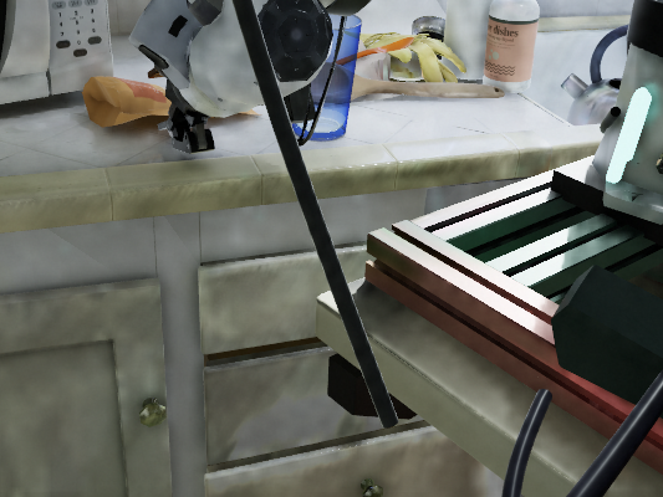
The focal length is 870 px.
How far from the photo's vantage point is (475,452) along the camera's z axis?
509 mm

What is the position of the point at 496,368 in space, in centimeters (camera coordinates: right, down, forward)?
(10.3, 7.5, 53.9)

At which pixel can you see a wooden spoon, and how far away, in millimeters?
(478, 90), 1178 millimeters

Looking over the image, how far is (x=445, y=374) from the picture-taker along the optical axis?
0.53 meters

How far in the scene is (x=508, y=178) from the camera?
103.2cm

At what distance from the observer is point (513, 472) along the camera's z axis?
37.9 cm

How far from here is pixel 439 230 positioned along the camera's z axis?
616 millimetres

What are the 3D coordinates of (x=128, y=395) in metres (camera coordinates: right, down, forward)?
(-0.231, 0.168, 0.999)

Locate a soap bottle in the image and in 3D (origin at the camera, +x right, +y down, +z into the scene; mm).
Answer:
(508, 56), at (239, -260, 1173)

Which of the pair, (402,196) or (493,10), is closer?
(402,196)

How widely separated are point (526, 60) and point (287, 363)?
0.52 m

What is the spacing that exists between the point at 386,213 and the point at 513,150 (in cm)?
16.5

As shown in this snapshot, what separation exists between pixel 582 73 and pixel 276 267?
0.90 metres

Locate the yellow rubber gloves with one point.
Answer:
(402, 68)

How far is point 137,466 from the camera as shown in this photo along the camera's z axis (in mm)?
1052

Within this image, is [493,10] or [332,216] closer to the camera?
[332,216]

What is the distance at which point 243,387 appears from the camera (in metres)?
1.04

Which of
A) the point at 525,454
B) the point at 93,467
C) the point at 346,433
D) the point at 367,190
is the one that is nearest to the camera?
the point at 525,454

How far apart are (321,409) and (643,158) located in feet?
1.95

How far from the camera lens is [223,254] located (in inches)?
38.54

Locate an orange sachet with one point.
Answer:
[115, 108]
